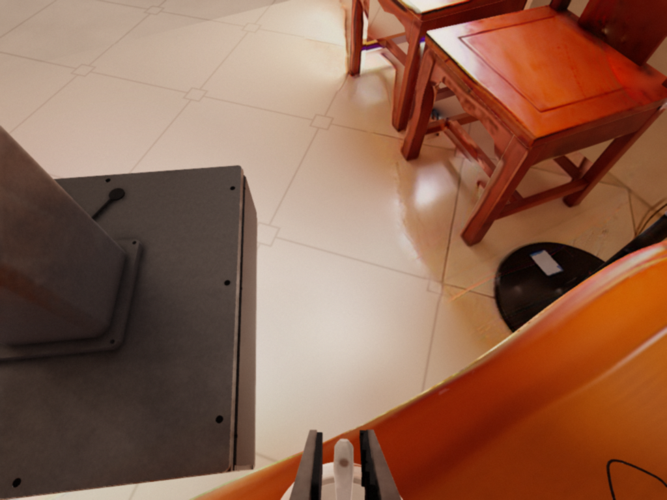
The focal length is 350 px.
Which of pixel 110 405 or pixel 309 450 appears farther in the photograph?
pixel 110 405

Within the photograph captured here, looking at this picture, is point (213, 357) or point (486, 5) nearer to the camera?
point (213, 357)

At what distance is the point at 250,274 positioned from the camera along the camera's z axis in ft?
2.233

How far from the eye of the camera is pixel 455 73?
0.908 m

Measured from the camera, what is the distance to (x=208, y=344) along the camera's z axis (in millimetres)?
518

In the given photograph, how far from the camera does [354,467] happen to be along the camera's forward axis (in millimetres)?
205

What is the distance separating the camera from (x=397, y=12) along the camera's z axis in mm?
1129

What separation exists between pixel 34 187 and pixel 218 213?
275mm

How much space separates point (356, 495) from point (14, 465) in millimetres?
470

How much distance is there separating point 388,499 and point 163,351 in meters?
0.475

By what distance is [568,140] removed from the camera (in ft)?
2.647

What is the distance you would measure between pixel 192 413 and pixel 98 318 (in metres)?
0.189

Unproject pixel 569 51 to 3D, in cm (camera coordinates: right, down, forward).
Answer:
(60.0, -50.4, 89.6)

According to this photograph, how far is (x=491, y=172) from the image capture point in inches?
43.91

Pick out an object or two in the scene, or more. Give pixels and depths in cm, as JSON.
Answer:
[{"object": "red wooden seat", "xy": [544, 66], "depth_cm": 86.4}, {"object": "white spoon", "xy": [345, 455], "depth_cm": 17.4}]

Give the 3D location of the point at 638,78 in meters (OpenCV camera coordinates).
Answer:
(0.724, -0.408, 0.837)

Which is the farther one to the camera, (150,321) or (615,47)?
(615,47)

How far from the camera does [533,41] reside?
0.921 metres
